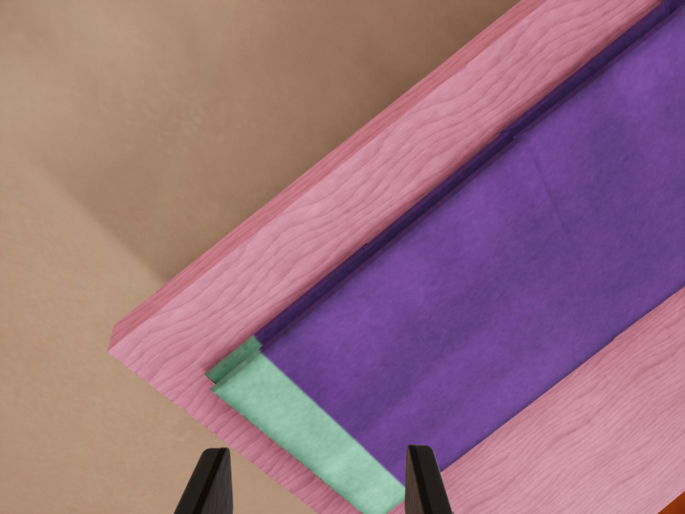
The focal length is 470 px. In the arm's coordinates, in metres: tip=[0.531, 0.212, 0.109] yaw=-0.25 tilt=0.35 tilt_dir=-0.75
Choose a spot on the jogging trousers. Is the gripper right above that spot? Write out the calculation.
Jogging trousers: at (612, 157)
Spot straight below the gripper: (274, 342)
Offset right in the picture ≈ 0.148 m
Offset up in the picture ≈ 0.062 m
Picture right, in the arm's axes = (cos(yaw), sin(yaw)) = (cos(-0.25), sin(-0.25)) = (0.969, -0.247)
Picture up, in the arm's axes = (-sin(yaw), cos(yaw)) = (0.247, 0.969)
Move = offset right × picture right + offset up × picture up = 0.148 × (0.969, -0.247) + 0.062 × (0.247, 0.969) = (0.159, 0.024) m
Goal = tip + move = (0.531, 0.212) + (0.159, 0.024) = (0.690, 0.236) m
Length of the move = √(0.159² + 0.024²) = 0.161 m
Lined up (within 0.02 m)? 0.161 ≥ 0.02, so no
